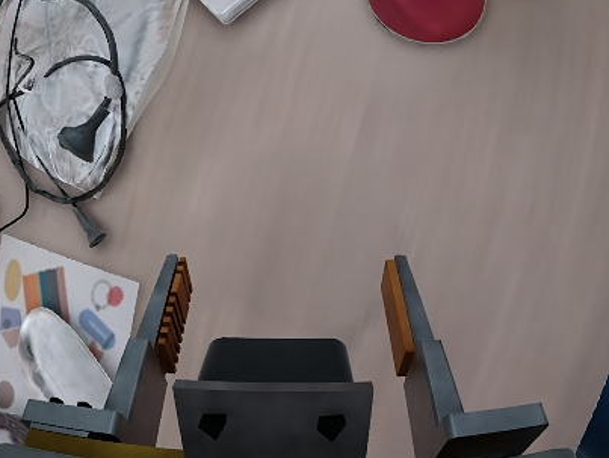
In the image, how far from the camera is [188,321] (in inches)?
12.40

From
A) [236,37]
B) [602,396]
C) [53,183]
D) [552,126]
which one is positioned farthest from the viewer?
[602,396]

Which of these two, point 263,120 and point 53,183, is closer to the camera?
point 263,120

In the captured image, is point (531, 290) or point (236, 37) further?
point (236, 37)

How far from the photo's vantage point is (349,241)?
0.982 feet

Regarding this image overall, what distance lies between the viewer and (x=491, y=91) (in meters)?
0.286

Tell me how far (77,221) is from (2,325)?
0.444 feet

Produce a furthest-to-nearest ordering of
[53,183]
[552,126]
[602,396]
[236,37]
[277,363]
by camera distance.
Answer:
[602,396]
[53,183]
[236,37]
[552,126]
[277,363]

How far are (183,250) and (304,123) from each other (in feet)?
0.412

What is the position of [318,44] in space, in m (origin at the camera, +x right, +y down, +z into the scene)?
(0.010, -0.133, 0.303)

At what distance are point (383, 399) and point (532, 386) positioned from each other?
111 millimetres

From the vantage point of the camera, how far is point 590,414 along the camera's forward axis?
272 millimetres

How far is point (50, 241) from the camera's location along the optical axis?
0.333 meters

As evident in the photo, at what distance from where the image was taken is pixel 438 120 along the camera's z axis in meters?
0.291

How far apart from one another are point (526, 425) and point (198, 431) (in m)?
0.075

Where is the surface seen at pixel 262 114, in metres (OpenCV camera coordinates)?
(-0.030, -0.081, 0.309)

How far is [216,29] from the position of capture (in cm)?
31.4

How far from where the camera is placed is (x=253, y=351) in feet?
0.226

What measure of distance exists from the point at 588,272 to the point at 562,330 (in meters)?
0.045

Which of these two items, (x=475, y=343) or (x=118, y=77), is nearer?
(x=475, y=343)

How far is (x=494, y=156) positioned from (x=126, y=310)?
0.959 feet

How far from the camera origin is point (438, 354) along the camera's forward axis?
11.2cm

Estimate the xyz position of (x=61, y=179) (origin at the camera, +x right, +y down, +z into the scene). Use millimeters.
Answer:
(-199, -41, 328)
